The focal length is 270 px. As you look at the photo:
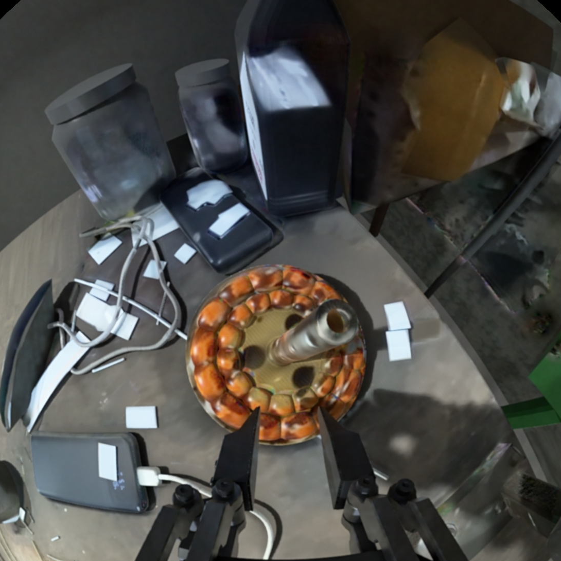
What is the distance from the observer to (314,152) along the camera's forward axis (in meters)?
0.212

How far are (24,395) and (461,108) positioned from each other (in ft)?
2.036

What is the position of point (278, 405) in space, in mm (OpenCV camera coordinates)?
(-1, 80, 158)

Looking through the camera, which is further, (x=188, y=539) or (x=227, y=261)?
(x=227, y=261)

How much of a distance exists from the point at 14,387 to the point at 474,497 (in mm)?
417

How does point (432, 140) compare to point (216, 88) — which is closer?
point (216, 88)

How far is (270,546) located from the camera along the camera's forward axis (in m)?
0.125

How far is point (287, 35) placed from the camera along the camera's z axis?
123 mm

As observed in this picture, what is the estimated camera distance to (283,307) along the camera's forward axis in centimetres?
18.6

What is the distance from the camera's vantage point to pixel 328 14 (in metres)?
0.112

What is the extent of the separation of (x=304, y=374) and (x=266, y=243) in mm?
128

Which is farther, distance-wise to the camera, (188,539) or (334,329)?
(334,329)

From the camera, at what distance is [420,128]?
0.253m

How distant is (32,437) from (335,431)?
29.3 cm

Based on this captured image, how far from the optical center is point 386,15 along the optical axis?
13.3 centimetres

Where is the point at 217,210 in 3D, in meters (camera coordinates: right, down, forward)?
(-0.064, -0.073, 0.266)

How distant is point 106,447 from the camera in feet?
0.511
